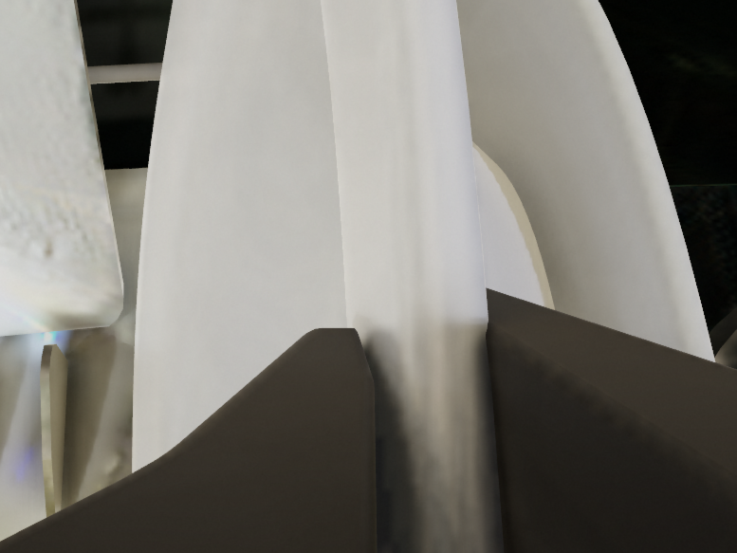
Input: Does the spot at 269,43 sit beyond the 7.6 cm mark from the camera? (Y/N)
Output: Y
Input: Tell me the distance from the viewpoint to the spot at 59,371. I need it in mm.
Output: approx. 335 mm
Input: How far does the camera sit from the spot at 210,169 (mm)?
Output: approx. 219 mm
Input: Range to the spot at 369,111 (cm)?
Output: approx. 7 cm
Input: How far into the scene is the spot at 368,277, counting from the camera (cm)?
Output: approx. 7 cm
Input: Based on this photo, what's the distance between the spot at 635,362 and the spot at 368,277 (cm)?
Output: approx. 3 cm
